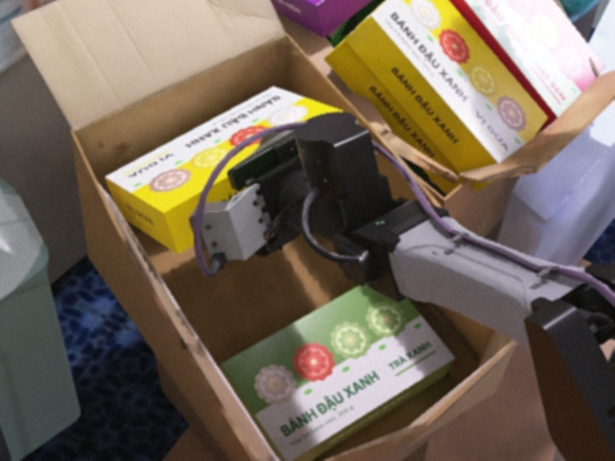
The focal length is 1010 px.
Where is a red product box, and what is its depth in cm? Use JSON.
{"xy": [543, 43], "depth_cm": 126.0}
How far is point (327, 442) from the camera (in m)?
1.11
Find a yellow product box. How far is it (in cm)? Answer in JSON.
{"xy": [399, 42], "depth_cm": 113.3}
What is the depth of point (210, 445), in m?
1.40
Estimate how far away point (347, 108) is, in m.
1.14
